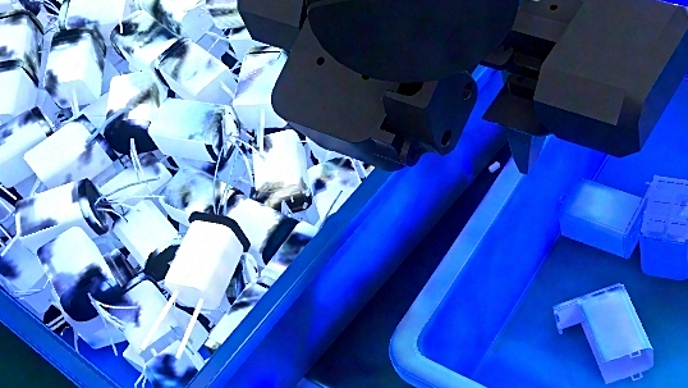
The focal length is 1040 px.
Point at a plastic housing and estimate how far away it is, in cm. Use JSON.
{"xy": [674, 252], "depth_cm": 53.4}
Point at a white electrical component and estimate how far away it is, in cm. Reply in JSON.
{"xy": [4, 40], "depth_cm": 64.8}
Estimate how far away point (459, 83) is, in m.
0.351
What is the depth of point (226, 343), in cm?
49.4
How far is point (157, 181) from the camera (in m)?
0.599
